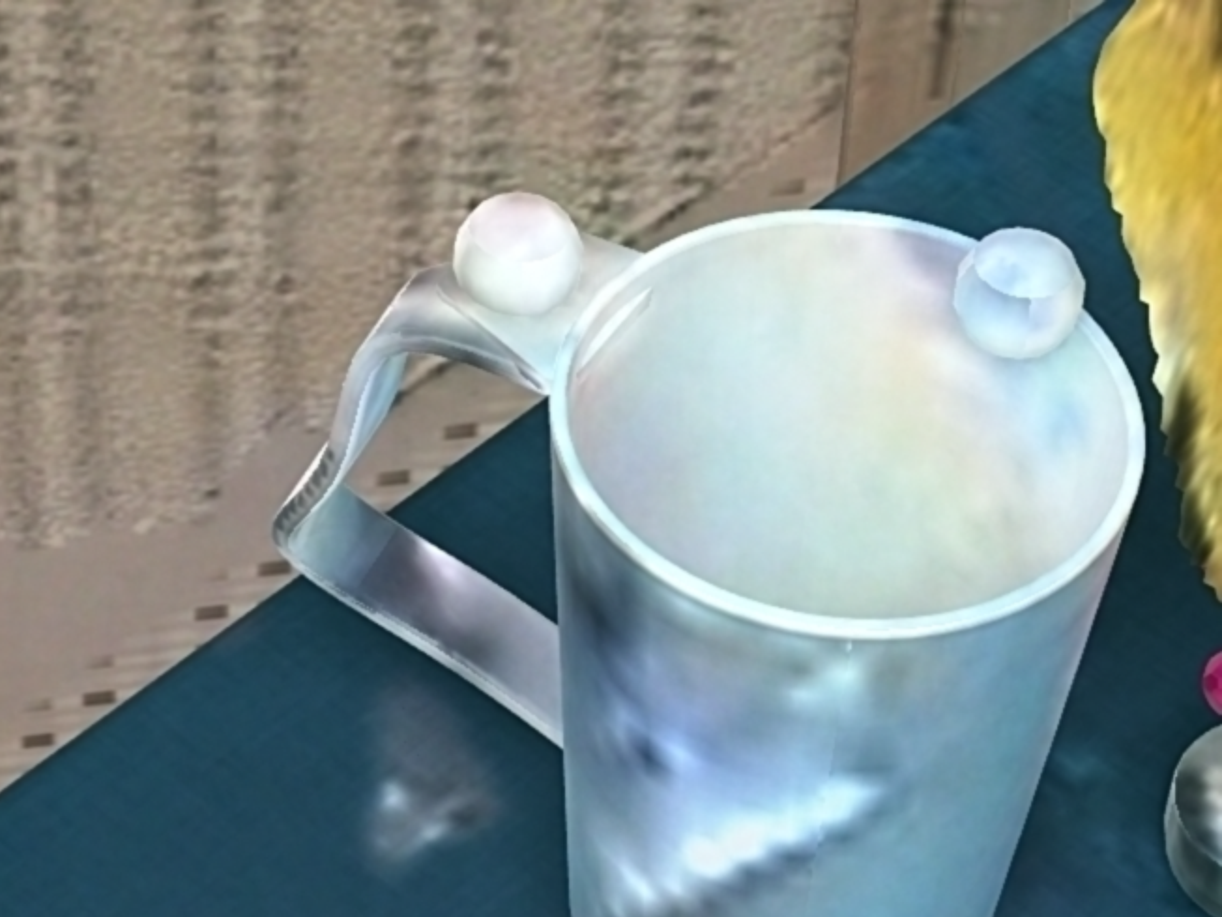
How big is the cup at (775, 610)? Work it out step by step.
Actual span ≈ 10.8 cm
Edge pixels: (318, 455), (1062, 708)
Span in pixels = √((1062 - 318)² + (708 - 455)²) = 786 px
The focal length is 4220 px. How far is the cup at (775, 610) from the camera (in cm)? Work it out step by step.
Distance = focal length × actual span / span in pixels = 4220 × 10.8 / 786 = 58.0 cm
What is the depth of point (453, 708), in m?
0.664
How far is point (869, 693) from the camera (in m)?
0.542
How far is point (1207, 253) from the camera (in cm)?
53.5
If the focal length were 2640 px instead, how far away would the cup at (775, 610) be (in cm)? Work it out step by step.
Distance = focal length × actual span / span in pixels = 2640 × 10.8 / 786 = 36.3 cm
